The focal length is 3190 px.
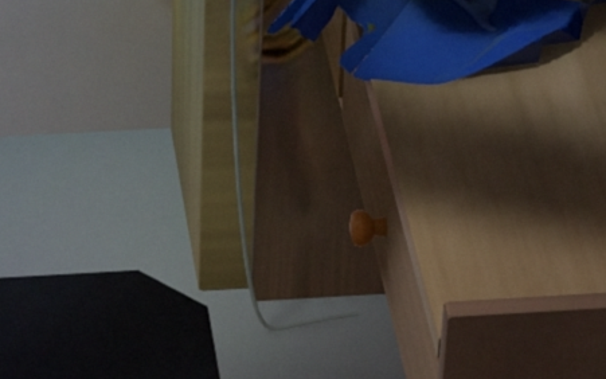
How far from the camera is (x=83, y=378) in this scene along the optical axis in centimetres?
299.9

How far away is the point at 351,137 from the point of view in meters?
2.695

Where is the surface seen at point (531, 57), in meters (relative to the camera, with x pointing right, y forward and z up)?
(0.183, 2.567, 0.106)

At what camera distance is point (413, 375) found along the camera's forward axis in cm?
244.0

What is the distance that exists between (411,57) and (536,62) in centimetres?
10.1

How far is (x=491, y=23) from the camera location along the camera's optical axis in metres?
2.599

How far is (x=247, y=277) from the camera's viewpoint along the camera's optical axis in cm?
338.1

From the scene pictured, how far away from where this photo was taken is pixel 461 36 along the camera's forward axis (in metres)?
2.589

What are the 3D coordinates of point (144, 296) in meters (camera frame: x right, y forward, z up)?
(-0.154, 3.098, -0.104)

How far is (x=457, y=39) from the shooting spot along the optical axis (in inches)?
101.79

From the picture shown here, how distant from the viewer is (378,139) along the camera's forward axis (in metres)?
2.549

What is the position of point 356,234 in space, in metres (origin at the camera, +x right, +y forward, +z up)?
(0.042, 2.518, -0.035)

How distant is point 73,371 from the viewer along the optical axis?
9.862ft
